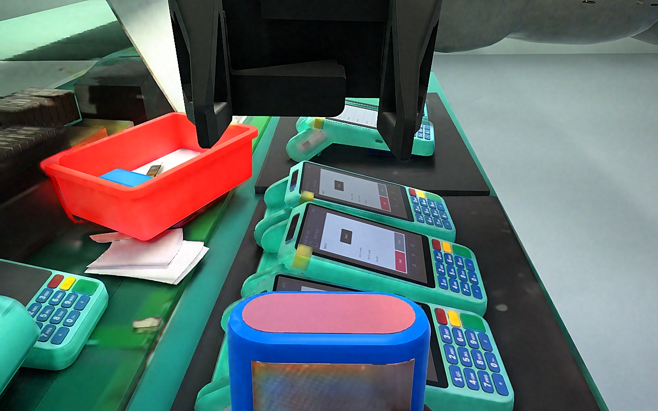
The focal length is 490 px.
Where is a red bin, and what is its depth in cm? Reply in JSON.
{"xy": [108, 200], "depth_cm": 42.2}
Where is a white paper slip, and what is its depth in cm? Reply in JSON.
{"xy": [185, 255], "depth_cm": 41.9}
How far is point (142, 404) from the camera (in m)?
0.303
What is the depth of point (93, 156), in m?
0.483
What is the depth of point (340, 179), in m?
0.451
